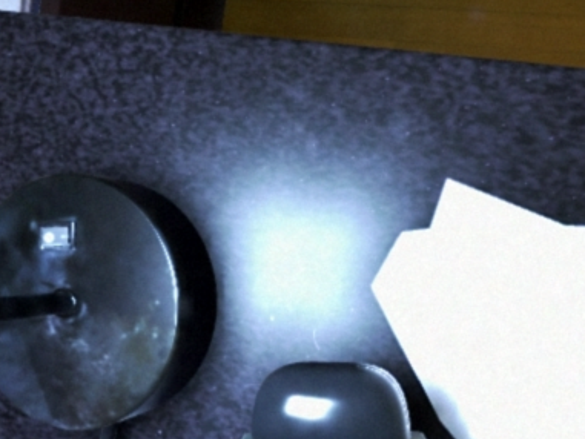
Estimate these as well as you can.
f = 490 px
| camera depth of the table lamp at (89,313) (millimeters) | 221 |
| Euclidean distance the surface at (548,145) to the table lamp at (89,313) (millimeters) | 208 |
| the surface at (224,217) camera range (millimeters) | 239 |
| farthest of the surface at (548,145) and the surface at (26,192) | surface at (26,192) |
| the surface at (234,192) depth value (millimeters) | 239 |
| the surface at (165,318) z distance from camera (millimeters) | 208 |
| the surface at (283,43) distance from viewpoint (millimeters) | 237 |
